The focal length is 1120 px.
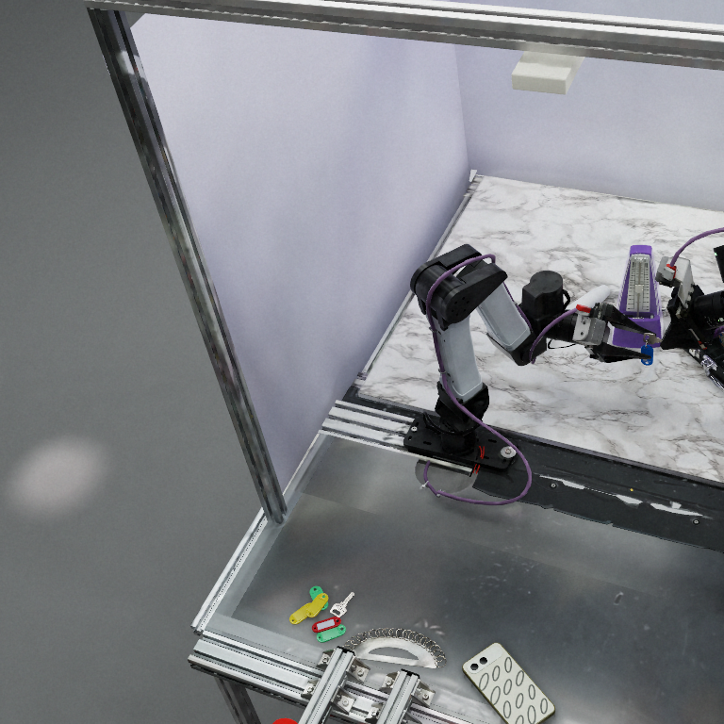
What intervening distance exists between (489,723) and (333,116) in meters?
1.028

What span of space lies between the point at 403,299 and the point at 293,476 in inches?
20.82

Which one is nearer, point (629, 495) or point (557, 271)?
point (629, 495)

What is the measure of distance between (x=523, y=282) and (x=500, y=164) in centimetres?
38.7

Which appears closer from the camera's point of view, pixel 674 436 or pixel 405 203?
pixel 674 436

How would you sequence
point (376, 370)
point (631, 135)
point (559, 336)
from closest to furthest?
point (559, 336) → point (376, 370) → point (631, 135)

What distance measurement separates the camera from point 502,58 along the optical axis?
237.1cm

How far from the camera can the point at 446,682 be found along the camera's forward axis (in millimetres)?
1727

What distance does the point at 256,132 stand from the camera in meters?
1.719

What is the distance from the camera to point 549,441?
203.3 cm

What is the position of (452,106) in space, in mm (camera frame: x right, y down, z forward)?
(197, -559, 2451)

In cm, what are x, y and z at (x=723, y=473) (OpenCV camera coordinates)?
(62.0, 19.1, 192.4)

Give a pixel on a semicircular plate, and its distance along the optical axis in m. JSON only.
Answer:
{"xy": [358, 649], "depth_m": 1.787}

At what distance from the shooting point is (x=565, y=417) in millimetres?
2060

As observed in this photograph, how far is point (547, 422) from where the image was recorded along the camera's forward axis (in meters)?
2.057

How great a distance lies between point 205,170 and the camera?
1.611 metres

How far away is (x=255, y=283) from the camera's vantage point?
5.918ft

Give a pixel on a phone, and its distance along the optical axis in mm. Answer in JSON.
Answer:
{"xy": [497, 689], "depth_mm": 1696}

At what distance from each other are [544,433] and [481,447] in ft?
0.400
